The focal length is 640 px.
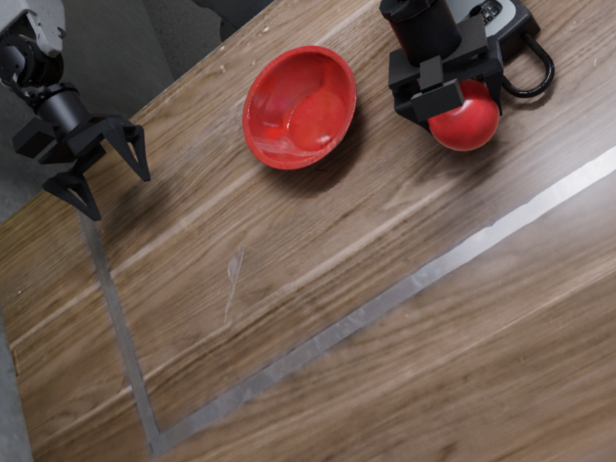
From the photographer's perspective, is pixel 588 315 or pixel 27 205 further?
pixel 27 205

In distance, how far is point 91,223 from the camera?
1014 mm

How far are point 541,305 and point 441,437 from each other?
177mm

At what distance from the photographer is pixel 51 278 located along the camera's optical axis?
1.03 meters

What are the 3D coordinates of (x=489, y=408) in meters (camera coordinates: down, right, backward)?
(0.187, 0.191, -0.668)

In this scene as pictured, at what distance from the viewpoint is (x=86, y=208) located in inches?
33.24

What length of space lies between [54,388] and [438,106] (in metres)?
0.73

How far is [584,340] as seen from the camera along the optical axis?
638 millimetres

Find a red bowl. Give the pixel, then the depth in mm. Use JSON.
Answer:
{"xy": [291, 121], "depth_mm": 864}

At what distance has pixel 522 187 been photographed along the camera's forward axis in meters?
0.70

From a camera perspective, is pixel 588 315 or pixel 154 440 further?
pixel 154 440

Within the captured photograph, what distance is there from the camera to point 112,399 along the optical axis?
91.9 cm

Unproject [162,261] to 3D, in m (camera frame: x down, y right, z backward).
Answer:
(0.044, -0.211, -0.928)

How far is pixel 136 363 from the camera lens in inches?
35.89

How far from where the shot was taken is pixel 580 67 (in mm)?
696

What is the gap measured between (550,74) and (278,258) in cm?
39.2

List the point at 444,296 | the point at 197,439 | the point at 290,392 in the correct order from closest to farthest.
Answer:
the point at 444,296 → the point at 290,392 → the point at 197,439

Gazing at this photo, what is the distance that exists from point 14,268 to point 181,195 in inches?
14.13
